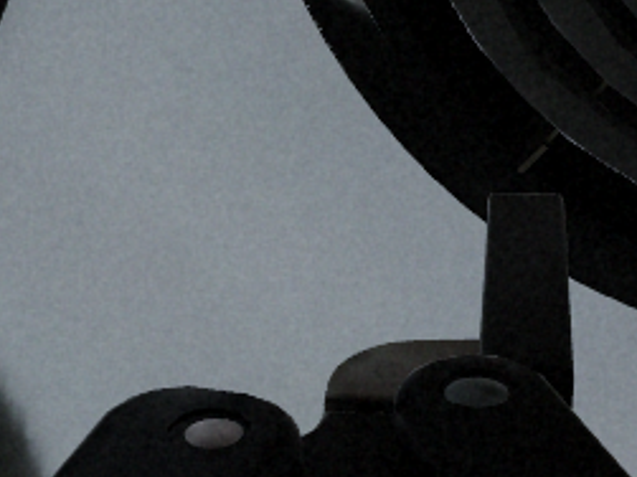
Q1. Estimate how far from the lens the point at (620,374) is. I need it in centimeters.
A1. 33.7 centimeters

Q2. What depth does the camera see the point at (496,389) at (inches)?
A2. 4.8 inches

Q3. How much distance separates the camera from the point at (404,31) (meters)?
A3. 0.296 meters

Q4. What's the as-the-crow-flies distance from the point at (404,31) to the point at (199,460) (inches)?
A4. 7.4 inches

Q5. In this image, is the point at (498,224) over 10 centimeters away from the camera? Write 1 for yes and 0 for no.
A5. 1

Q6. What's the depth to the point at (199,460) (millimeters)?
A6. 115 millimeters

